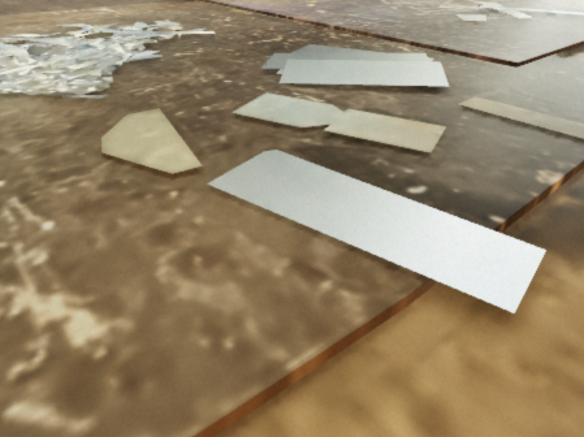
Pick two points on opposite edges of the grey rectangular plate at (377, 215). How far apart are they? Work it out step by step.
Actual size ~ 13.0 cm
Opposite edges: (245, 162), (530, 282)
Apparent size = sqrt((530 - 245)**2 + (282 - 162)**2) = 309 px
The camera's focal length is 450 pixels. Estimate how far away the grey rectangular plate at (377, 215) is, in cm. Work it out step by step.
Distance from the camera = focal length * actual size / apparent size = 450 * 13.0 / 309 = 18.9 cm
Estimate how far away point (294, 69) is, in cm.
36.2
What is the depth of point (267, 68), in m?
0.373
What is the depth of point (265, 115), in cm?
28.7
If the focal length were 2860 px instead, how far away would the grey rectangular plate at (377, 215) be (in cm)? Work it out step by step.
Distance from the camera = focal length * actual size / apparent size = 2860 * 13.0 / 309 = 120.3 cm
